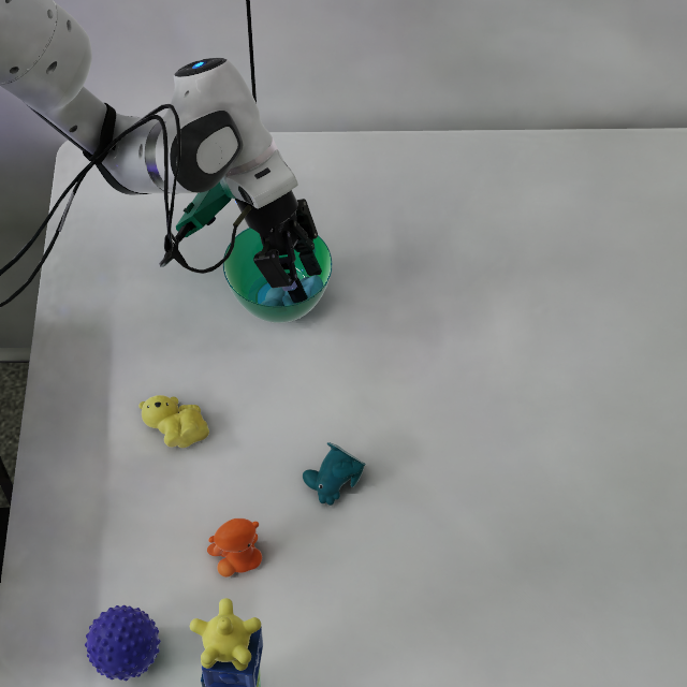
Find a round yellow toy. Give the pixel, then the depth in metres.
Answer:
(233, 645), 1.235 metres

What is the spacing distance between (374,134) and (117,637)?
924 mm

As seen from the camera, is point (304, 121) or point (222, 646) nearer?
point (222, 646)

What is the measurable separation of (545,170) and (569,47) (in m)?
0.192

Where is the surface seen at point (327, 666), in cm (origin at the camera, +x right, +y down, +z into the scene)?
(-1.9, 38.5, 149.3)

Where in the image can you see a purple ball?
(117,641)

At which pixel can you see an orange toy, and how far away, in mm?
[244, 538], 1511 mm

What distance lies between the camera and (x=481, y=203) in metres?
1.907

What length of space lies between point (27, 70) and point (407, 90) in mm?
743

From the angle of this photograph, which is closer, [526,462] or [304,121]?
[526,462]

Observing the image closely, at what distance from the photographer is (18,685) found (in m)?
1.474

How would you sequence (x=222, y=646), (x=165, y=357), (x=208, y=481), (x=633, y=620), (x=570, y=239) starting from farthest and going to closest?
(x=570, y=239), (x=165, y=357), (x=208, y=481), (x=633, y=620), (x=222, y=646)

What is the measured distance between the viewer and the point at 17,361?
248.5 centimetres

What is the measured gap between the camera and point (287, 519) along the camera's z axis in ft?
5.254

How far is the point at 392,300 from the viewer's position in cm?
180.1

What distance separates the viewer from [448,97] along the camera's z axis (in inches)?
76.26

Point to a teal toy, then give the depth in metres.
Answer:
[336,468], 1.586 metres

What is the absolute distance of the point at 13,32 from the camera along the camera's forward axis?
1297 millimetres

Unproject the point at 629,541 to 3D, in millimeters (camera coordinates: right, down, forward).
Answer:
(364, 252, 1590)

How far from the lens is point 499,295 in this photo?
1.808 m

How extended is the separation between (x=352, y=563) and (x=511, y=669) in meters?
0.233
